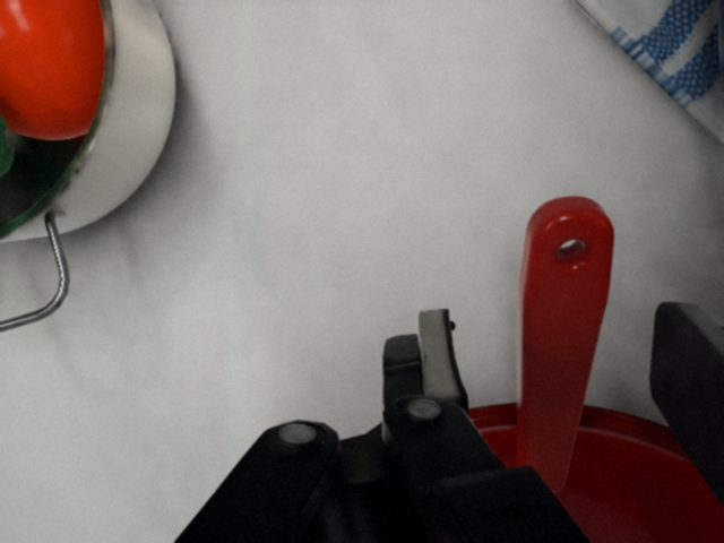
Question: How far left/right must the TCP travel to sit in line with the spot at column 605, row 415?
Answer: right by 19 mm

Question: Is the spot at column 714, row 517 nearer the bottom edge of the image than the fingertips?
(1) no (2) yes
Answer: (2)

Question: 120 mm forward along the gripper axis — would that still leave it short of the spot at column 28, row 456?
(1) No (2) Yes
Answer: (1)

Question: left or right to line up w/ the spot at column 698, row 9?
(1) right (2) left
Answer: (1)

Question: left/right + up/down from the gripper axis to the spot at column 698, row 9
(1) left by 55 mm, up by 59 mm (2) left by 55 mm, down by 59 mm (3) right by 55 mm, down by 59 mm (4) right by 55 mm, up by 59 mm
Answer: (4)

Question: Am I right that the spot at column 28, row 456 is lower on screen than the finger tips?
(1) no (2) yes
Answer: (2)

